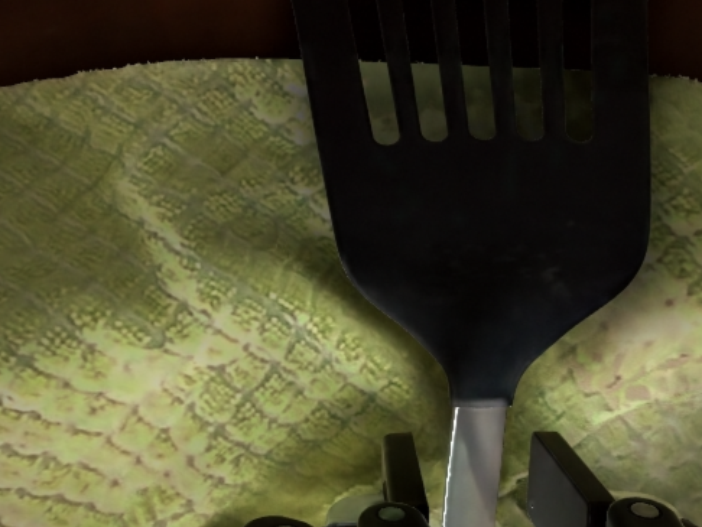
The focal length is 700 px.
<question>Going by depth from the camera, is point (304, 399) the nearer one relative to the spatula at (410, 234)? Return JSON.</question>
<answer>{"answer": false}</answer>
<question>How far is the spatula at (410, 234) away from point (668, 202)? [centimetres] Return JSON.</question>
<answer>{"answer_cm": 6.2}</answer>
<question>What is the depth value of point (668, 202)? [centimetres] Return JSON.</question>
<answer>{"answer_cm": 15.8}</answer>
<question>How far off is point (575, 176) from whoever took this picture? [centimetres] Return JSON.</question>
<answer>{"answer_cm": 14.9}</answer>
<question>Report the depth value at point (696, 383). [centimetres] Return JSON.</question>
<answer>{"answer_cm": 16.8}</answer>
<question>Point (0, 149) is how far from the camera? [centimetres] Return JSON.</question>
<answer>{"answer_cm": 17.3}</answer>
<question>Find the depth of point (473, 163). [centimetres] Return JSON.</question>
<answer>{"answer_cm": 15.1}</answer>
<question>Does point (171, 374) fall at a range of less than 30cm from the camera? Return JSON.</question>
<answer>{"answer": true}</answer>
